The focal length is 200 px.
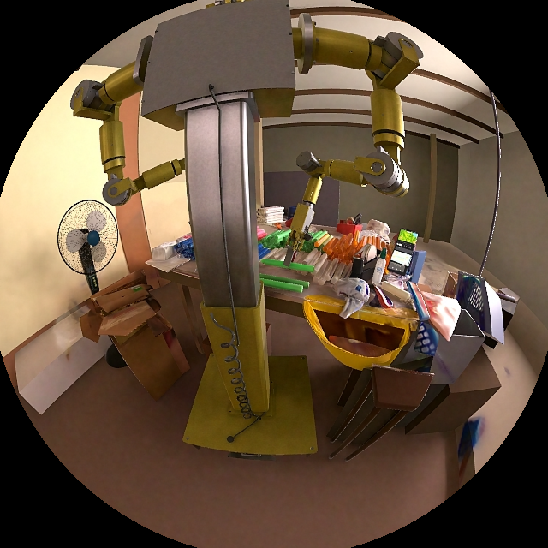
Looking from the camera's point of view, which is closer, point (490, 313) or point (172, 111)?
point (172, 111)

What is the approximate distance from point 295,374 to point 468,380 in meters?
0.825

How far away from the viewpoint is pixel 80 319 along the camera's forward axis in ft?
2.236

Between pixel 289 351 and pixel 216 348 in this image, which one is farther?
pixel 289 351

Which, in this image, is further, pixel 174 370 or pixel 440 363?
pixel 174 370

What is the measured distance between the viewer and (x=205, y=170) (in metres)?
0.305

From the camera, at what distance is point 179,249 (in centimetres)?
92.7

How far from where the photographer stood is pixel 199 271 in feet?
1.282

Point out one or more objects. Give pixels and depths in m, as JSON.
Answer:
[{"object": "electric fan", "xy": [78, 238], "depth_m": 0.707}, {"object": "brown cardboard box", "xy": [141, 348], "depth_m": 0.794}, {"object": "brown stool", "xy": [414, 384], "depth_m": 0.354}, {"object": "yellow bag", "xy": [384, 334], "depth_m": 0.500}]

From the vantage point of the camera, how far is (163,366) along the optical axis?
0.931m

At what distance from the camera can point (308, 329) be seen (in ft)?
4.989

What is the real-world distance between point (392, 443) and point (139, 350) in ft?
4.567

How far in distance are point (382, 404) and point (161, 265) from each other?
1012 mm

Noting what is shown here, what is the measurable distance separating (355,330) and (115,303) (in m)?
1.033

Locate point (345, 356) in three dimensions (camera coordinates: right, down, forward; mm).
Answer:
(200, 231, 490)

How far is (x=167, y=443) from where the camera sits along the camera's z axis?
0.633 m

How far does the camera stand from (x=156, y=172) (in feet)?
1.625

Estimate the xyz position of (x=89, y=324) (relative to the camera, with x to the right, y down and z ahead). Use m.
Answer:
(-0.939, 0.255, 0.659)
